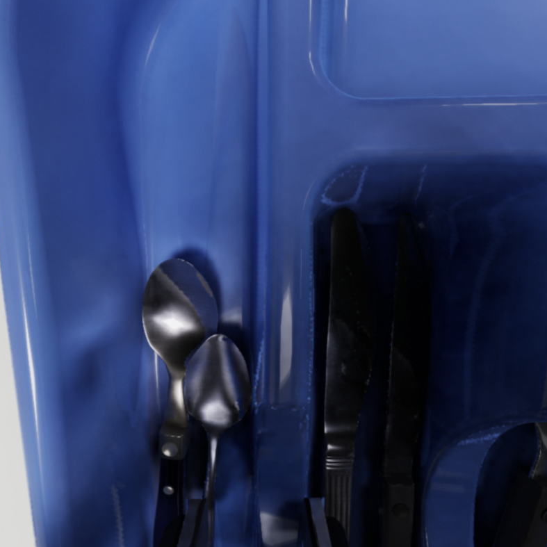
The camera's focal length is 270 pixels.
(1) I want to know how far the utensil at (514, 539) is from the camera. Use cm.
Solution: 10.2 cm
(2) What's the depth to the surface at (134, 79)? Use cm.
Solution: 9.5 cm
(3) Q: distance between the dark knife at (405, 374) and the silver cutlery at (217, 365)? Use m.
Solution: 0.073 m
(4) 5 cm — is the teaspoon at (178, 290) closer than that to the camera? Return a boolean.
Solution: false
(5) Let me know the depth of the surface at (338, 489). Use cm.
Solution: 10.6 cm
